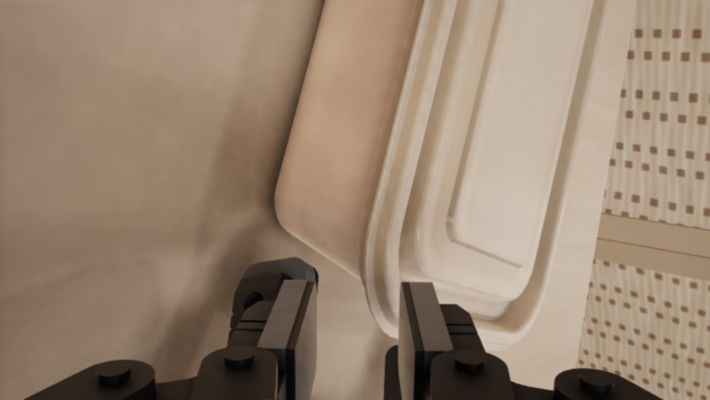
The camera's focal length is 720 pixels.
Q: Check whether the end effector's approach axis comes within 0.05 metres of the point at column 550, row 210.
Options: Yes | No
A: No
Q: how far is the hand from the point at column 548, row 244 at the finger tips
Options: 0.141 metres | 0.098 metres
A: 0.141 metres
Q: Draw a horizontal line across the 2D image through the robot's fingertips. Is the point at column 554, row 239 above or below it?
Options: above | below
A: above
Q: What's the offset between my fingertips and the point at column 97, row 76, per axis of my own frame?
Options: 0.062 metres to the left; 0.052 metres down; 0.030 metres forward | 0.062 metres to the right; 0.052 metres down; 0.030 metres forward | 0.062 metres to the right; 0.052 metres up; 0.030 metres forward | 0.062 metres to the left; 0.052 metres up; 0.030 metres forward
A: 0.062 metres to the left; 0.052 metres up; 0.030 metres forward
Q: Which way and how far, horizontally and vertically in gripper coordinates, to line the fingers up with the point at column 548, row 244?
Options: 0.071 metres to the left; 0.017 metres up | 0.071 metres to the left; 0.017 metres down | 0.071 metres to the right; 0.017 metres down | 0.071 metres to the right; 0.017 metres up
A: 0.071 metres to the right; 0.017 metres down
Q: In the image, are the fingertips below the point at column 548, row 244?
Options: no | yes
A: yes
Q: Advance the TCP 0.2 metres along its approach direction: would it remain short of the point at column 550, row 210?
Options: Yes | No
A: No
